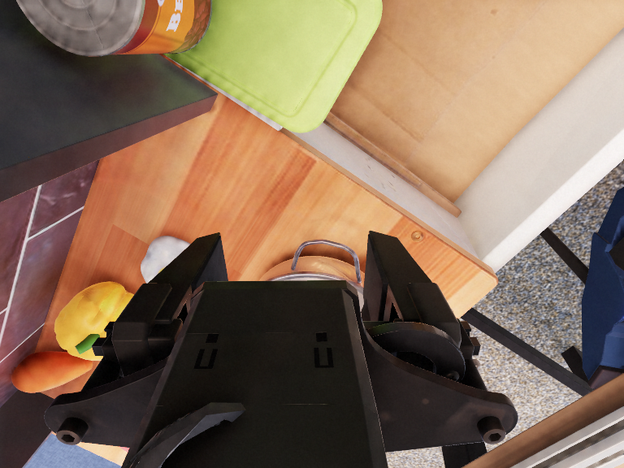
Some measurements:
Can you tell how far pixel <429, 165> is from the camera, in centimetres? 29.7 cm
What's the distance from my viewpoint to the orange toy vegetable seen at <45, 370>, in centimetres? 28.7 cm
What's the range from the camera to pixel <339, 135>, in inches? 10.9 in
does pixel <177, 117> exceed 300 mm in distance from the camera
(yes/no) No
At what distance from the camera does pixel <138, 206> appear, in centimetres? 23.2 cm
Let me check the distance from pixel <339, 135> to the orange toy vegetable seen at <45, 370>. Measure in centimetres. 29.1 cm
